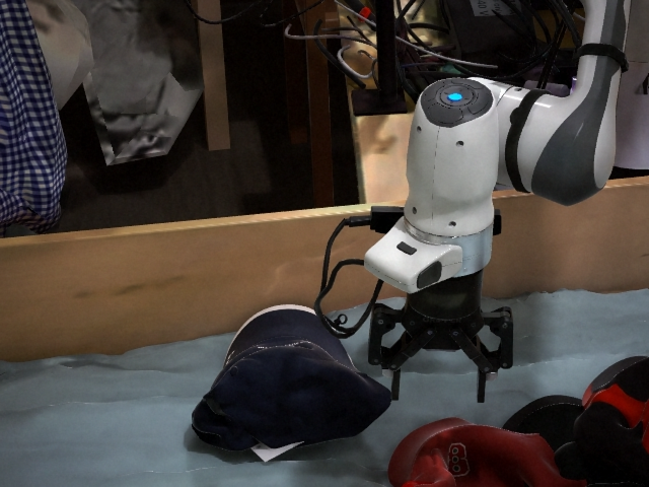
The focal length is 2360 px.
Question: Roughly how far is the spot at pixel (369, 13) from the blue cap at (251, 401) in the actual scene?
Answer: 98 centimeters

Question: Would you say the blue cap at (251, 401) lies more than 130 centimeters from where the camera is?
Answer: Yes

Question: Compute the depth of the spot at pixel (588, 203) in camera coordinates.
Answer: 268 centimeters

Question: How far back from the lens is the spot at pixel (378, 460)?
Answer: 256 centimeters

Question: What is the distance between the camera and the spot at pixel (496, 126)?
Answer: 223 centimeters

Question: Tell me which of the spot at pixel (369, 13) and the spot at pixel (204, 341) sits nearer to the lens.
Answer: The spot at pixel (204, 341)

